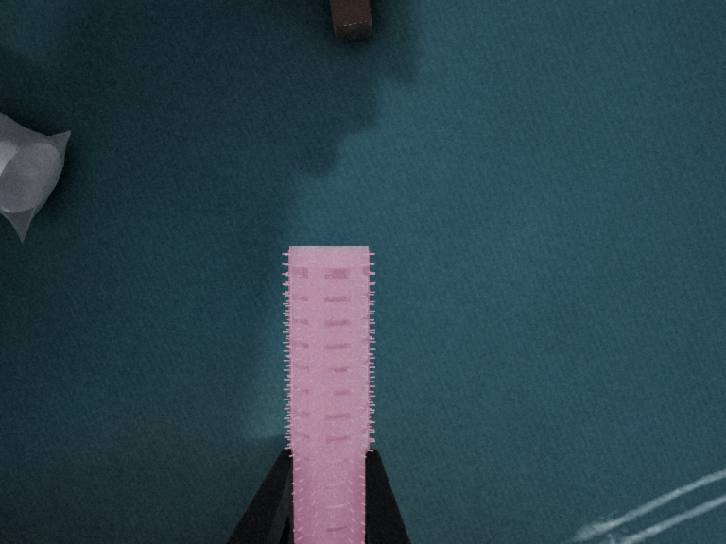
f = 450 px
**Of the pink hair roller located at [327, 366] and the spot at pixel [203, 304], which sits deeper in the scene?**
the spot at pixel [203, 304]

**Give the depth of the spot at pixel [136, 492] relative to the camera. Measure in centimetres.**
22.6 cm

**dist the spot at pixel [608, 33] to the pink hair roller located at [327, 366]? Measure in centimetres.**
19.6 cm

